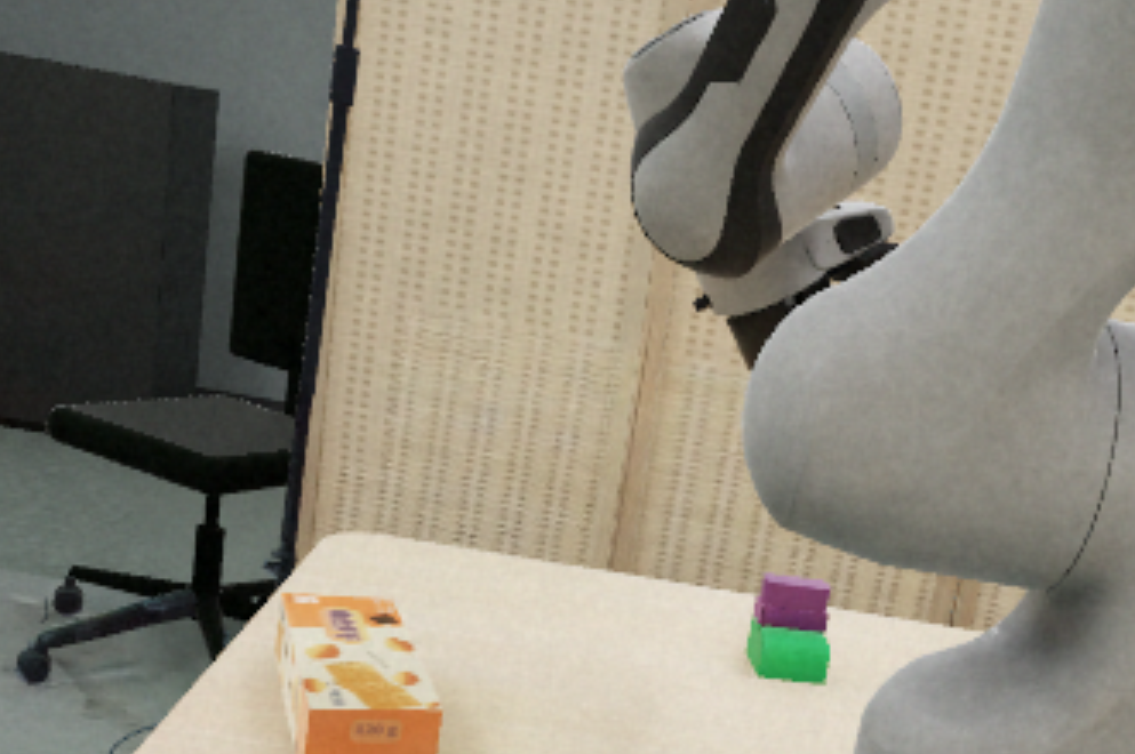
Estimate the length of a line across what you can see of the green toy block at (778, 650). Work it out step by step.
Physical span: about 7.4 cm
Opposite edges: (747, 644), (829, 660)
Apparent span = sqrt((829 - 747)^2 + (660 - 644)^2) = 84 px
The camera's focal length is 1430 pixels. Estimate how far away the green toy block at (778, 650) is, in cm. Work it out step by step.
Depth = focal length * physical span / apparent span = 1430 * 7.4 / 84 = 126.0 cm
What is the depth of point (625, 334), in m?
2.000
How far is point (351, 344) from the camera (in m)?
2.088
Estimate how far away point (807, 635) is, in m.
1.281
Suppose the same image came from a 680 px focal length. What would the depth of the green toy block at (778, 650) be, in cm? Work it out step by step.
Depth = focal length * physical span / apparent span = 680 * 7.4 / 84 = 59.9 cm
